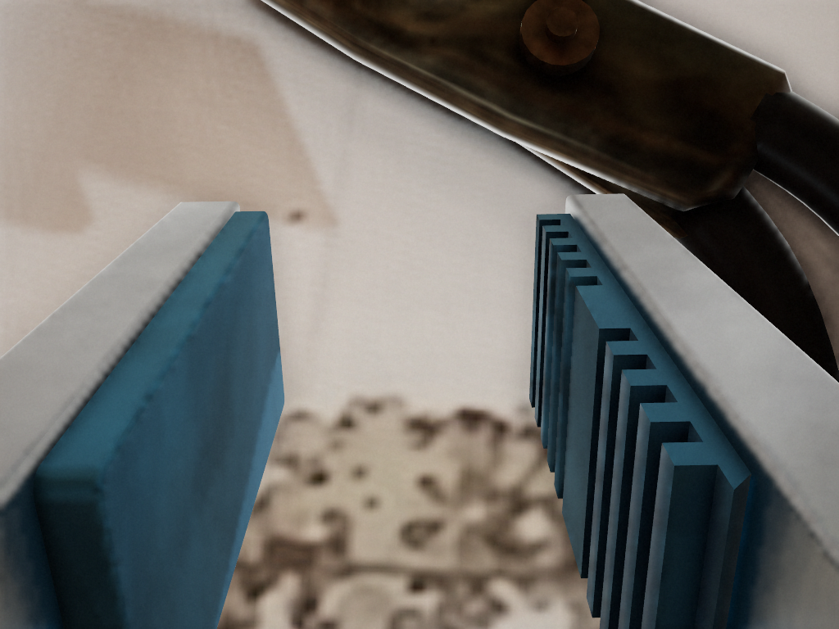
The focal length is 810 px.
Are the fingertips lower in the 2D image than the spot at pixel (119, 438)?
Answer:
no
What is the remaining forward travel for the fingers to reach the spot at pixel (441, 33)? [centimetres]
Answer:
4.6 cm
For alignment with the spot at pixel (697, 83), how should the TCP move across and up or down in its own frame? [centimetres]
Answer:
4.1 cm to the right, 1.8 cm up
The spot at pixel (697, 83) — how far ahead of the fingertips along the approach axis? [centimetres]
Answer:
4.1 cm
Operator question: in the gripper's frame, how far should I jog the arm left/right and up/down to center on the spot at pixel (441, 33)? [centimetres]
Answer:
0.5 cm to the right, 2.4 cm up
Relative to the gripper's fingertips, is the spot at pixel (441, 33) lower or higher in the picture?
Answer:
higher
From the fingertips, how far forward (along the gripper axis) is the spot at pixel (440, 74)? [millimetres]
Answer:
43 mm
